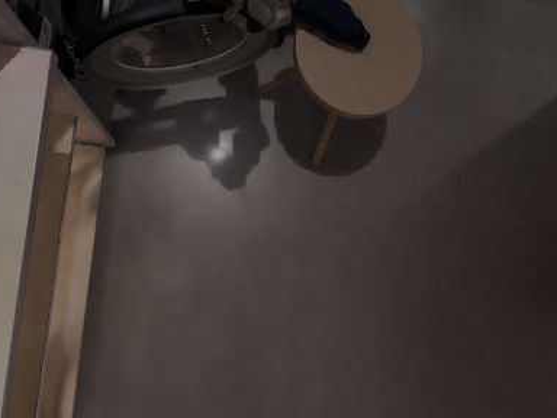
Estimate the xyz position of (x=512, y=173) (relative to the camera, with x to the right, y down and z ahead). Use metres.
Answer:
(0.860, -0.131, 1.856)

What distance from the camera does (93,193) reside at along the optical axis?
1586 mm

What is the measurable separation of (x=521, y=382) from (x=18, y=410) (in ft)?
5.19

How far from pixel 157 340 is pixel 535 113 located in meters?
1.56

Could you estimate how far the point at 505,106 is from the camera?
1.87m

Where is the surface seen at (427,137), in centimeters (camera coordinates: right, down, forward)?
(52.9, -25.6, 181.5)

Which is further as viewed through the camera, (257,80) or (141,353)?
(257,80)

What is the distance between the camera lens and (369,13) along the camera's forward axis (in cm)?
132.1

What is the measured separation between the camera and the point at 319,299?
5.620ft

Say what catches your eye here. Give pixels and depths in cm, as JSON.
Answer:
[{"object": "stool", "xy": [395, 73], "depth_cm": 132.0}]

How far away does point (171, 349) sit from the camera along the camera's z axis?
1631 millimetres

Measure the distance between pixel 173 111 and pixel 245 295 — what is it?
25.16 inches

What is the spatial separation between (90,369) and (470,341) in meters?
1.26

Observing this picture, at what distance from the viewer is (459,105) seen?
1843 mm

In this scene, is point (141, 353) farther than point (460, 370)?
No

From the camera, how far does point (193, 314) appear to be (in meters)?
1.65

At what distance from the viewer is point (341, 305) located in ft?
5.65
